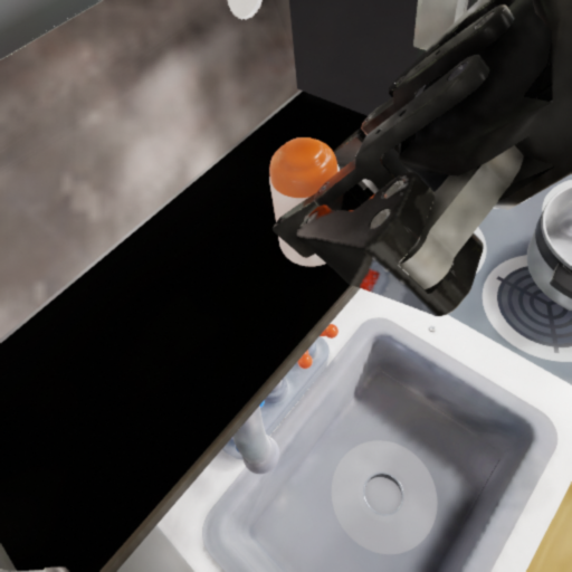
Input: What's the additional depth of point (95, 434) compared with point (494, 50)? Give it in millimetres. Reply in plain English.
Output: Seen from the camera, point (95, 434) lies further off than point (494, 50) by about 68mm.
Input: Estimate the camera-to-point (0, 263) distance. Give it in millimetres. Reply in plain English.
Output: Point (0, 263) sits 204mm from the camera.
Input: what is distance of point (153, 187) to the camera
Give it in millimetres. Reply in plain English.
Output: Point (153, 187) has a depth from the camera of 250mm.
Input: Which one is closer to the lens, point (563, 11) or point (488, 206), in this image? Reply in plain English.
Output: Checking point (563, 11) against point (488, 206), the one with less depth is point (563, 11).
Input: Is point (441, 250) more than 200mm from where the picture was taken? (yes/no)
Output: No.
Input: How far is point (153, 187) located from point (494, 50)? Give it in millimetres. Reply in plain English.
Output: Straight-line distance, point (153, 187) to point (494, 50): 187mm.
